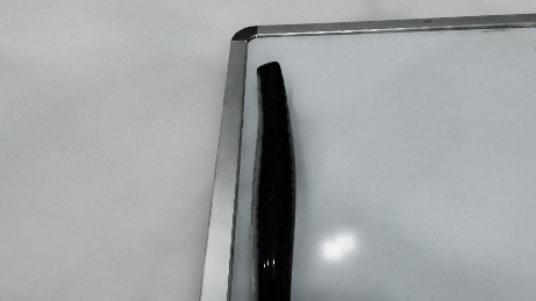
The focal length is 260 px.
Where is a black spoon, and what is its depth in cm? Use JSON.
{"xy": [277, 276], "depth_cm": 8.9}
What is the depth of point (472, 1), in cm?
22.6
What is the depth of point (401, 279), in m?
0.112
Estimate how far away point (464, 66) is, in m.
0.172
